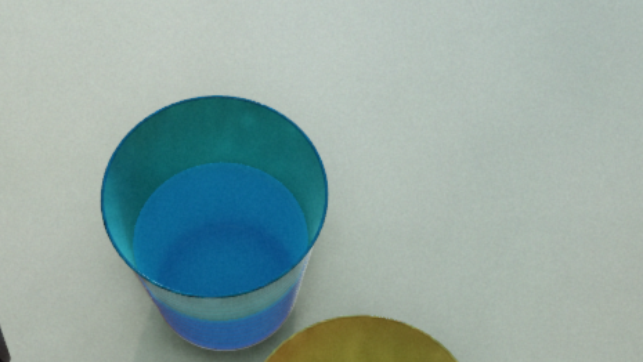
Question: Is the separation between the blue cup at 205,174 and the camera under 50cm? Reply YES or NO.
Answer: NO

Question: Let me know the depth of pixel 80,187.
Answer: 63.9cm

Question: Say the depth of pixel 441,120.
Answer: 65.3cm

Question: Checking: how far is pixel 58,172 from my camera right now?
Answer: 64.2cm

